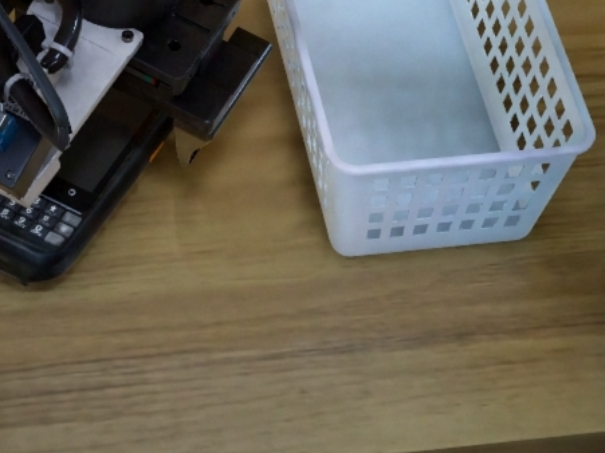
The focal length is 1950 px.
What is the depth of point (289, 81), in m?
1.00
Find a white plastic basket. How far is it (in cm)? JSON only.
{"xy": [393, 38], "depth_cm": 102.9}
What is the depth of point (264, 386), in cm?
88.7
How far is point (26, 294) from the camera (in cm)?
91.2
